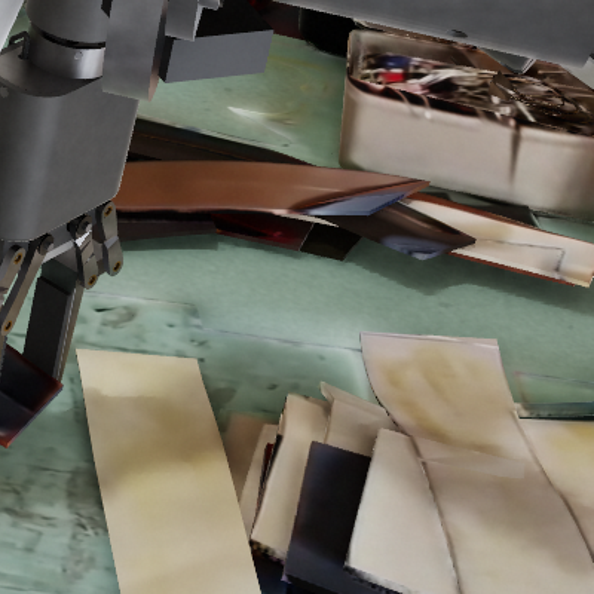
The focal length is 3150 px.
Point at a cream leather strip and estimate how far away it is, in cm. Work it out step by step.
Pixel: (190, 493)
Endpoints: (99, 485), (226, 459)
Apparent span = sqrt((226 - 99)^2 + (485 - 459)^2) = 130 px
Real span: about 6.5 cm
Distance from the camera = focal length * real span / apparent span = 3150 * 6.5 / 130 = 157.5 cm
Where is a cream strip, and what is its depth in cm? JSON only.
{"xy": [516, 557], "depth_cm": 152.3}
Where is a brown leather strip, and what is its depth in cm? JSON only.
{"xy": [259, 186], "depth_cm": 177.2}
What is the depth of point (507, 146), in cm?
182.2
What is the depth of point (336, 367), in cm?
168.4
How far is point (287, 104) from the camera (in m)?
1.90
